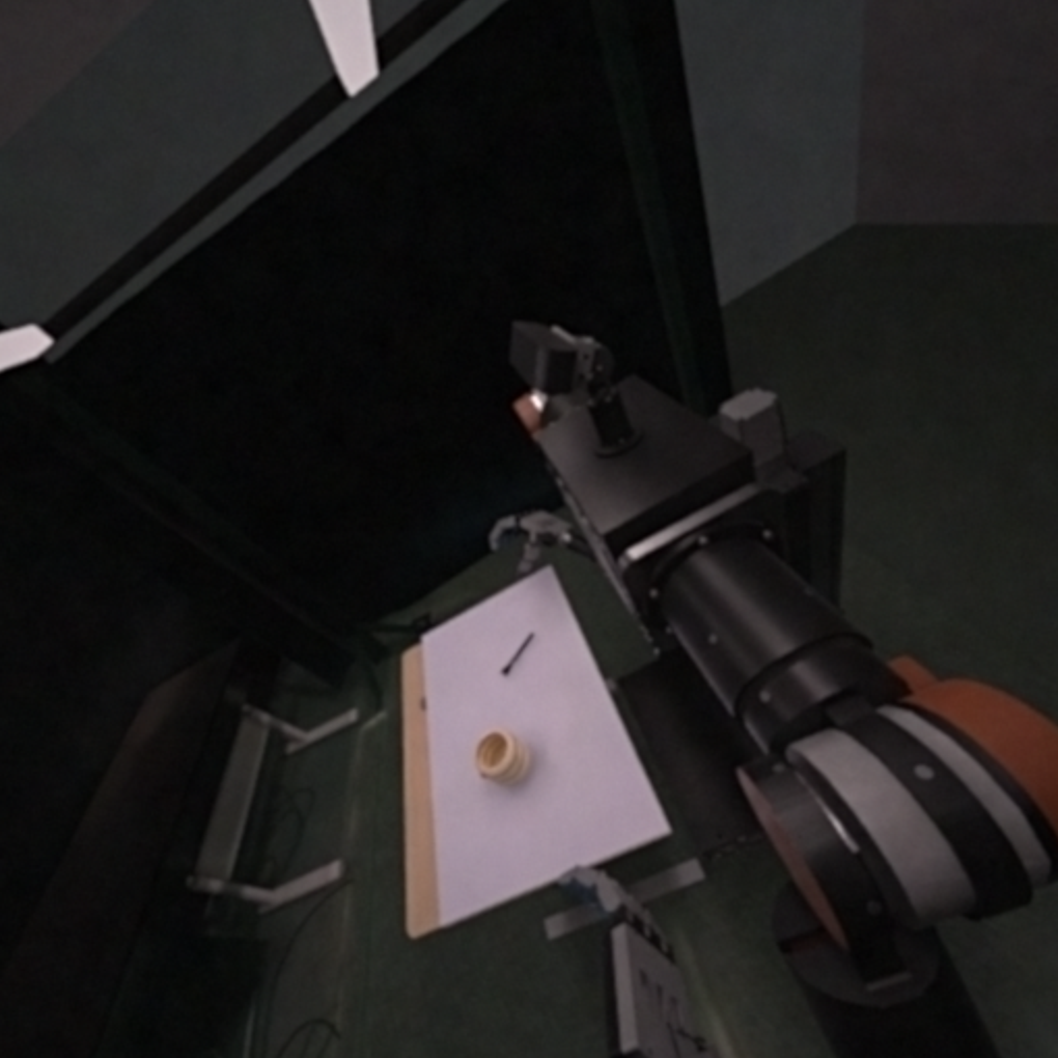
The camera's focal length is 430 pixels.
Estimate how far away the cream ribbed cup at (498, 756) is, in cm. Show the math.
Physical size ≈ 12.9 cm
Edge pixels: (477, 745), (528, 771)
Size in pixels = √((528 - 477)² + (771 - 745)²) = 57 px
Depth = focal length × physical size / size in pixels = 430 × 12.9 / 57 = 97.3 cm
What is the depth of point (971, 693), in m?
0.29
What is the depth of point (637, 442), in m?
0.55
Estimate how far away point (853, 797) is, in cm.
27.8
